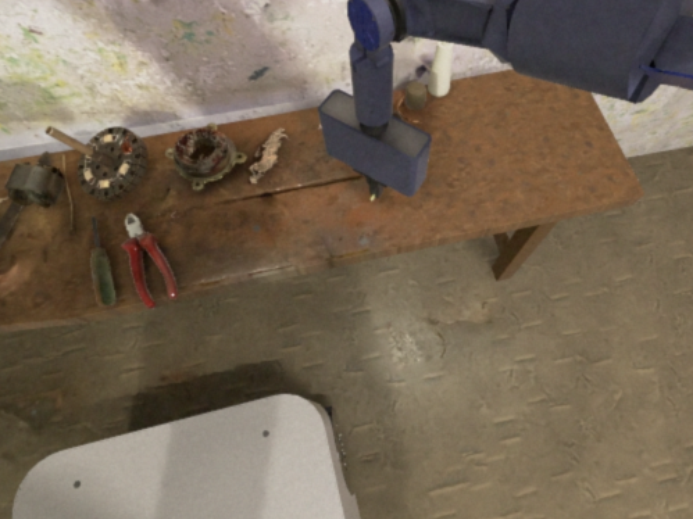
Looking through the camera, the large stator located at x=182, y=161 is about 683 mm away.
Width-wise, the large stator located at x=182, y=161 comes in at 107 mm.
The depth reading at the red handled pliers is 656 mm.
